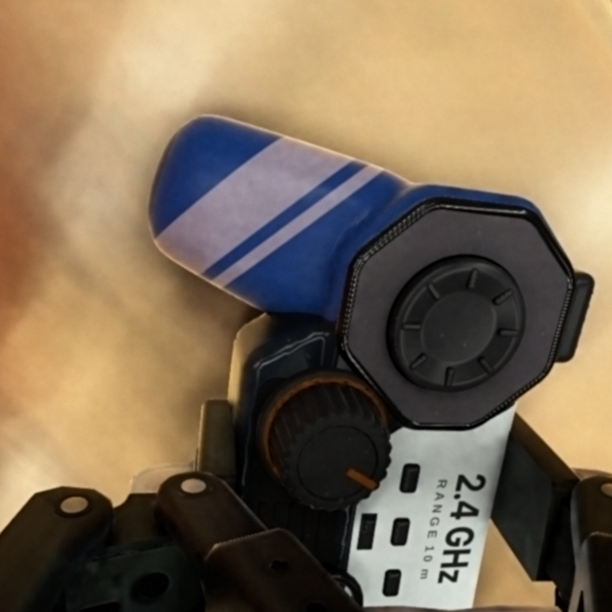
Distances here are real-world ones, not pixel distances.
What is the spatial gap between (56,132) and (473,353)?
0.10 meters

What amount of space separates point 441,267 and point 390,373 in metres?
0.02

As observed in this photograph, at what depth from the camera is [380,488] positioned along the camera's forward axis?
0.479 ft

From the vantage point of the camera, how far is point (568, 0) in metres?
0.16

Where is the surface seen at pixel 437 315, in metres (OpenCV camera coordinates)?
(0.024, 0.002, 0.135)

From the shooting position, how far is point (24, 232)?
0.16 meters

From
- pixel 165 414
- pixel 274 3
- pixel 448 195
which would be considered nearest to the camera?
pixel 448 195

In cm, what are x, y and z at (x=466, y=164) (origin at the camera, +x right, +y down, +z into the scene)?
(3.7, -3.2, 17.1)

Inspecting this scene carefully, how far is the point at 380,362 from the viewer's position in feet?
0.45

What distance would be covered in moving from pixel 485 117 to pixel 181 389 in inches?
3.77

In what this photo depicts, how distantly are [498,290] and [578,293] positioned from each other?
0.084 ft

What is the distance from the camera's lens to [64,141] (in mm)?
159

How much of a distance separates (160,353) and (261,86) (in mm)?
66

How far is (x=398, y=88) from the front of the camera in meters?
0.17

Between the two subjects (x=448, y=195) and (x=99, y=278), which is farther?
(x=99, y=278)

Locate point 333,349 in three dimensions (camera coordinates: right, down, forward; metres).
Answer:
(0.005, 0.008, 0.137)

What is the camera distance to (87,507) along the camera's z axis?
0.349 ft

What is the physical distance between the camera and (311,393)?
13.4 centimetres

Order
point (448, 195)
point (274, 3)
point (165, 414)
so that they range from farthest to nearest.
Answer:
point (165, 414) → point (274, 3) → point (448, 195)

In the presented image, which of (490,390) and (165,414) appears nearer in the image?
(490,390)

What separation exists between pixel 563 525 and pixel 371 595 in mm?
45

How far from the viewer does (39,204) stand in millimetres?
162

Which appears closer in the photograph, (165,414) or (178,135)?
(178,135)
